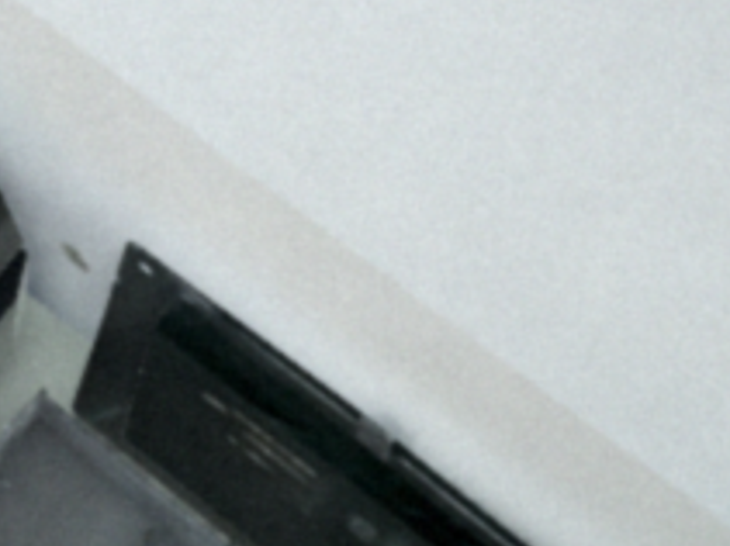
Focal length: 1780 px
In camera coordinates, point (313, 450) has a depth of 1.56 m.
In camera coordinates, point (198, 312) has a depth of 1.55 m.
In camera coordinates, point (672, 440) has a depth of 1.21 m.
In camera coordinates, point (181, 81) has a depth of 1.23 m.
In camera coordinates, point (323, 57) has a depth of 1.08 m.
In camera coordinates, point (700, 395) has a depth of 1.13 m.
